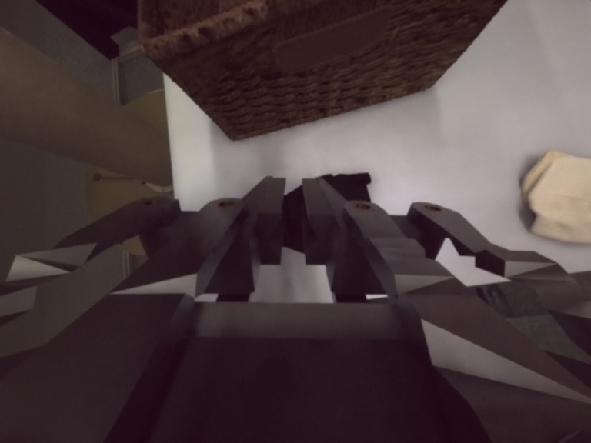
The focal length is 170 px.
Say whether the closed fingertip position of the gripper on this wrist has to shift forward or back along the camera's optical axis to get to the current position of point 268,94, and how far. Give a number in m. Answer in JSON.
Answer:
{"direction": "forward", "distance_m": 0.070}

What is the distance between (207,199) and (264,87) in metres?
0.15

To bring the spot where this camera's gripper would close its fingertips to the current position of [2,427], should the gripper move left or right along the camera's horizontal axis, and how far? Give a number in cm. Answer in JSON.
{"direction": "left", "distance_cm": 1.8}

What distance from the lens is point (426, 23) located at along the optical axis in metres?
0.14

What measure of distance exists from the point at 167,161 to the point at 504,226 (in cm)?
66.0

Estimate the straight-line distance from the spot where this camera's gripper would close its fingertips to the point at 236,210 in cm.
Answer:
6.7

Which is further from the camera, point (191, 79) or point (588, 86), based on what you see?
point (588, 86)

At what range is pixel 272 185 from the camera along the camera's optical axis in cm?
8.8

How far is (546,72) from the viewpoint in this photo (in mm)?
181

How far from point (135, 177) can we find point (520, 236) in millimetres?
721

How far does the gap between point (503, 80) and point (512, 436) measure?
0.32m

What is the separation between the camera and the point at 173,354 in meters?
0.02

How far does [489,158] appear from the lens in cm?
18.3

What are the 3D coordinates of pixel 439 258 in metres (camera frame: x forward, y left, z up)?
(0.183, -0.150, -0.039)

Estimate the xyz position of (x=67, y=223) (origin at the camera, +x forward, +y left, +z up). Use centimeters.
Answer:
(110.0, 143.6, -1.2)

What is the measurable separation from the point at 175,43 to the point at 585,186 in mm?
360

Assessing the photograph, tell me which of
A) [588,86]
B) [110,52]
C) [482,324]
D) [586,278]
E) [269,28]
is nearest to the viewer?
[482,324]

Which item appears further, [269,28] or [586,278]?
[586,278]

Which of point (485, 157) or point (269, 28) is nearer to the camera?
point (269, 28)

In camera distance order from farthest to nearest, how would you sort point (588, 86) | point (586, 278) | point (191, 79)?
point (586, 278), point (588, 86), point (191, 79)

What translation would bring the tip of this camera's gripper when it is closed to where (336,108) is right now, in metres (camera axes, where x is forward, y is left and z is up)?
(0.097, -0.050, 0.118)

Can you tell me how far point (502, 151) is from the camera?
0.595ft

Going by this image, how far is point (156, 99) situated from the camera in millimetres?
602

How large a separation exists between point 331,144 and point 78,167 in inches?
67.66

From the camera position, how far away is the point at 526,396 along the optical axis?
1.4 cm

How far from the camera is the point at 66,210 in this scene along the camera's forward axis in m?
1.11

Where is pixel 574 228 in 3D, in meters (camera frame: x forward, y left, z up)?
(0.155, -0.247, -0.006)
